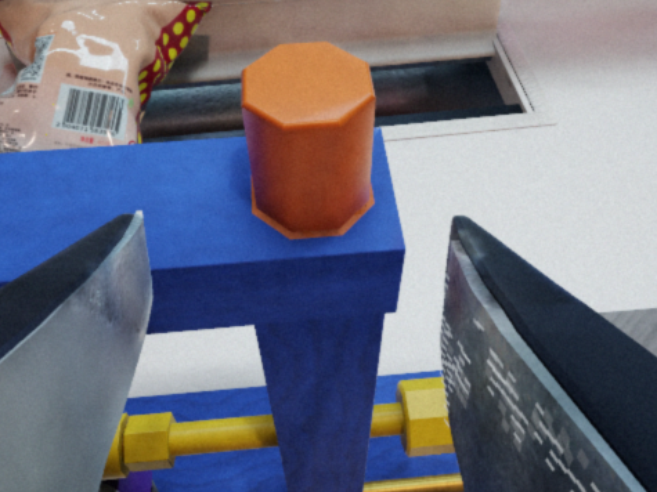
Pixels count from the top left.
* **the surface at [280, 20] offset from gripper (L/R):** left by 0.039 metres
* **finger alignment to the surface at [299, 449]:** left by 0.006 metres, down by 0.109 metres
* **tool-frame up/down offset to the surface at [354, 289]:** down by 0.026 metres
* **fingers to the orange octagonal prism forward along the tool axis:** 0.022 metres
* **the surface at [354, 289] horizontal offset from tool tip:** right by 0.008 metres
